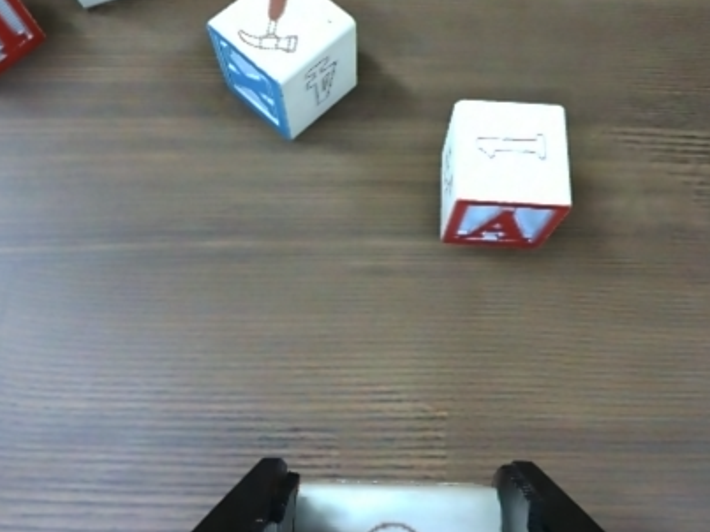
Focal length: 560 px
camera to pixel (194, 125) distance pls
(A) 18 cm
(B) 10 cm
(A) 18 cm

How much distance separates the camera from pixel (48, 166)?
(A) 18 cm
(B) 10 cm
(A) 18 cm

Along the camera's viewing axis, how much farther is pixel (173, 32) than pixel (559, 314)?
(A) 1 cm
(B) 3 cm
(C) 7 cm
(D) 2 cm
(B) 3 cm

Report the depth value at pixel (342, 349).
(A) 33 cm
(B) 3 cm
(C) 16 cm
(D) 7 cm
(C) 16 cm

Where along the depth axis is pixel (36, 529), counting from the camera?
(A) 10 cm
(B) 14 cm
(B) 14 cm

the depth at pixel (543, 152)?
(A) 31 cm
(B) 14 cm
(B) 14 cm

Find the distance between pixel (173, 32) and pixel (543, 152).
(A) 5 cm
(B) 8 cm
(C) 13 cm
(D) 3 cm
(C) 13 cm

